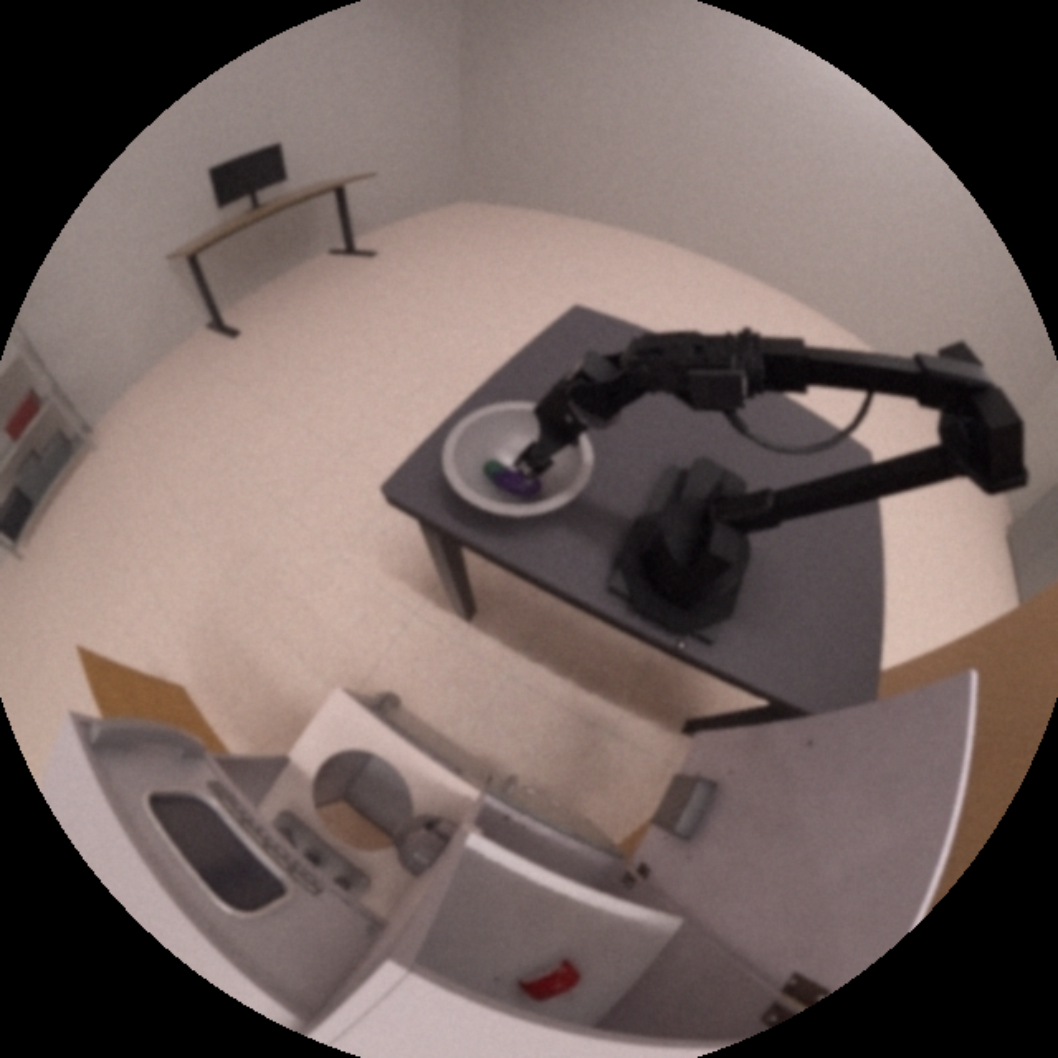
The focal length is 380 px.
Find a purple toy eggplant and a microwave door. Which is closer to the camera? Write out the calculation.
Purple toy eggplant: at (526, 488), depth ~ 45.1 cm
Microwave door: at (276, 880), depth ~ 15.2 cm
Comparison: 15.2 < 45.1
Answer: microwave door
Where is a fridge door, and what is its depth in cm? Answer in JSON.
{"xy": [845, 817], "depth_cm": 15.9}
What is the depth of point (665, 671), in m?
0.935
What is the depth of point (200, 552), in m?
1.026
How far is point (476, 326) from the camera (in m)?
1.723
